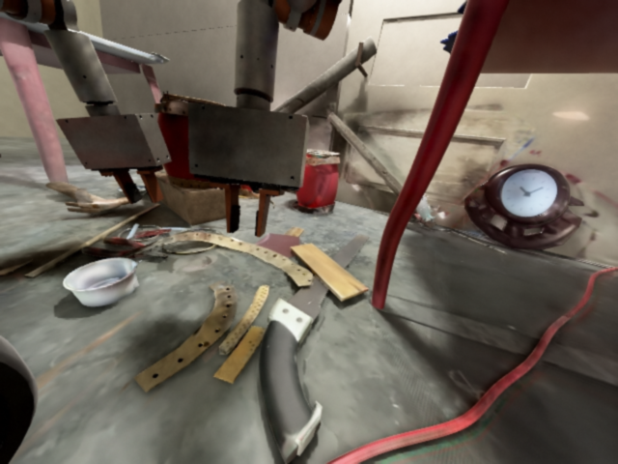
### Please report the distance between the lens and the small white dish near (x=105, y=291).
Options: 29.9 inches | 19.2 inches | 8.0 inches | 12.4 inches
12.4 inches

### Please report the distance between the lens and the hand saw near (x=288, y=337).
Options: 11.1 inches | 5.2 inches
11.1 inches

### Please report the distance between the lens and the long grey pole near (x=335, y=75).
Options: 10.2 inches | 31.3 inches | 5.8 inches | 17.9 inches
31.3 inches

### Please report the distance between the lens and the clock near (x=542, y=205).
Options: 44.3 inches | 15.9 inches | 26.6 inches | 73.8 inches
26.6 inches

### Please report the distance between the lens and the red drum near (x=323, y=185).
Options: 30.0 inches | 10.4 inches | 17.7 inches
30.0 inches

